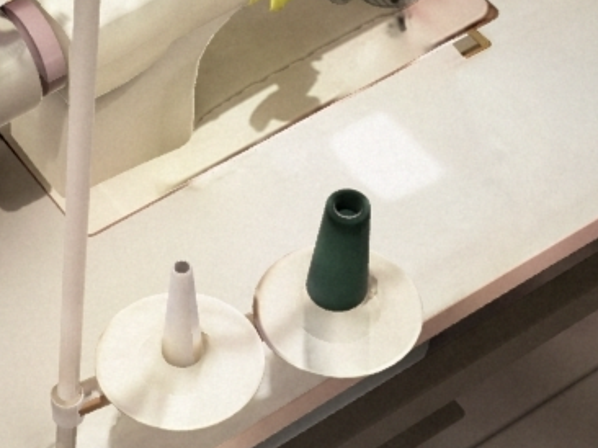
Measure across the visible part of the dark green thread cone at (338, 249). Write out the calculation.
Real span ≈ 4.1 cm
Opposite edges: (315, 246), (368, 253)
Span in pixels = √((368 - 315)² + (253 - 246)²) = 53 px
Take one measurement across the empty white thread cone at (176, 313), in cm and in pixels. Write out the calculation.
Real span ≈ 2.4 cm
Opposite edges: (165, 313), (197, 313)
Span in pixels = 197 - 165 = 32 px
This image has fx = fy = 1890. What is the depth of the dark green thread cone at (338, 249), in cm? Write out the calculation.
Distance from the camera = focal length × real span / span in pixels = 1890 × 4.1 / 53 = 146.2 cm
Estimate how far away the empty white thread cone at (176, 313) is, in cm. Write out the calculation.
Distance from the camera = focal length × real span / span in pixels = 1890 × 2.4 / 32 = 141.8 cm
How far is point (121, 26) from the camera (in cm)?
157.9
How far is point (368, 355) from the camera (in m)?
1.460
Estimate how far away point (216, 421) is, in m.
1.409
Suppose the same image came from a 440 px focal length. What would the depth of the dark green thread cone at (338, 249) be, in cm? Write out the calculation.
Distance from the camera = focal length × real span / span in pixels = 440 × 4.1 / 53 = 34.0 cm
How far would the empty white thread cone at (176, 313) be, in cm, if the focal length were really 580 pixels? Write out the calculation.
Distance from the camera = focal length × real span / span in pixels = 580 × 2.4 / 32 = 43.5 cm
